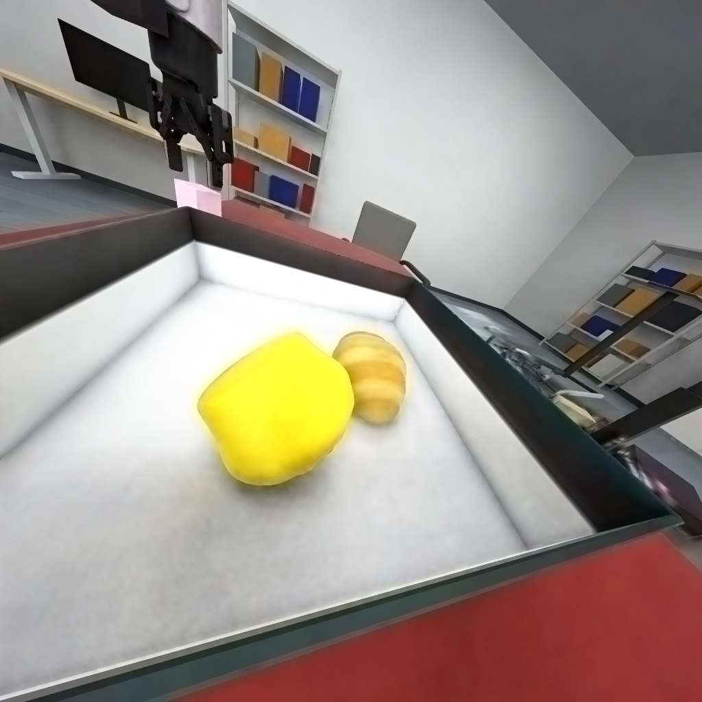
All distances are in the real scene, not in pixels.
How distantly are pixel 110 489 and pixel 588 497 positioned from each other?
0.212m

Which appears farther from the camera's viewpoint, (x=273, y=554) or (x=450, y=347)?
(x=450, y=347)

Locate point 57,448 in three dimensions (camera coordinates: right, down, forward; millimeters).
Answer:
(-123, 41, 85)

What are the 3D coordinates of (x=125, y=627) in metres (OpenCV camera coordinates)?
(-0.068, 0.083, 0.061)

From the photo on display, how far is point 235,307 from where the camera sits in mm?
204

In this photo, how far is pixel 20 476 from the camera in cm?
7.6

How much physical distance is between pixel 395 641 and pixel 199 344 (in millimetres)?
192

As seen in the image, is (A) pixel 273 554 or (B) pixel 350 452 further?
(B) pixel 350 452

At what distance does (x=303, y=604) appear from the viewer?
7.5 centimetres

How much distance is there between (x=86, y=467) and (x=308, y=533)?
9.7cm

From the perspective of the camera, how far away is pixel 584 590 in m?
0.115

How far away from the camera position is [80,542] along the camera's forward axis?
7.0 cm

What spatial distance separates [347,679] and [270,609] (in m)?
0.034

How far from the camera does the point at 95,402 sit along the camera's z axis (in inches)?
4.03

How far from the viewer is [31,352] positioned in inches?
3.27

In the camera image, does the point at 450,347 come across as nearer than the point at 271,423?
No

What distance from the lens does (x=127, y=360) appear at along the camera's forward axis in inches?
4.91
